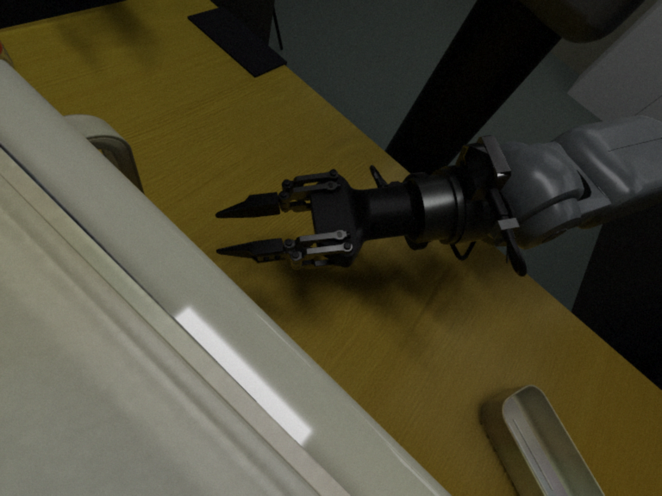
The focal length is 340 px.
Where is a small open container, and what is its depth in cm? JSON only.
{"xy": [552, 465], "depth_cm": 42.5}
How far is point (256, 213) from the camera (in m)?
0.326
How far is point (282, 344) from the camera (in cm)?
15.1
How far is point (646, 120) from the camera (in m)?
0.376
